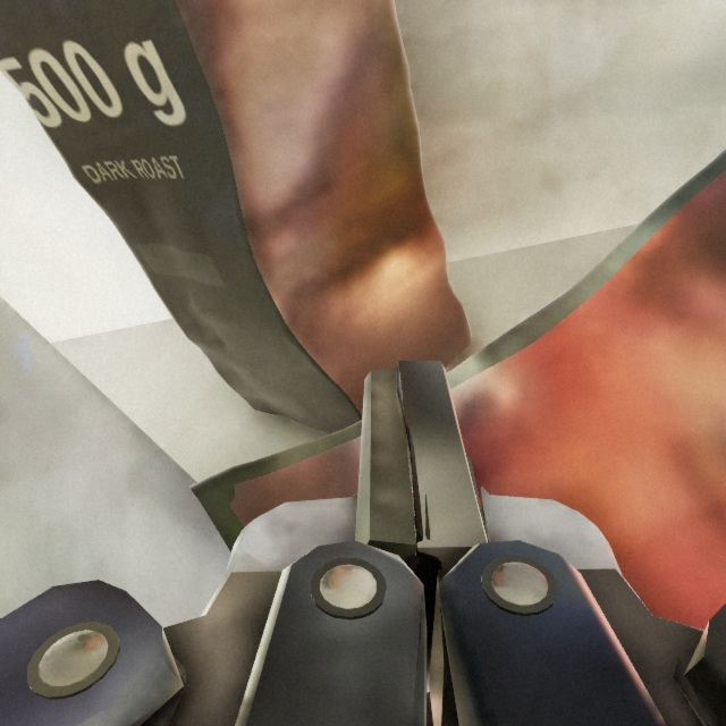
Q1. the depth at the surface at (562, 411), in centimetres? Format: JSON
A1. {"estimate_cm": 10.6}

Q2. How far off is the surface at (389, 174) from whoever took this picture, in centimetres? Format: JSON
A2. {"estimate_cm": 14.2}

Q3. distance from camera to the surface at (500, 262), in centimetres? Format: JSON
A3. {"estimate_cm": 22.3}

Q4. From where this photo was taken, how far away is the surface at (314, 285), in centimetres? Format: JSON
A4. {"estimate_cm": 15.0}

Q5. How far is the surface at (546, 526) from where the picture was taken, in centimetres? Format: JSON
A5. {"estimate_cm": 6.1}

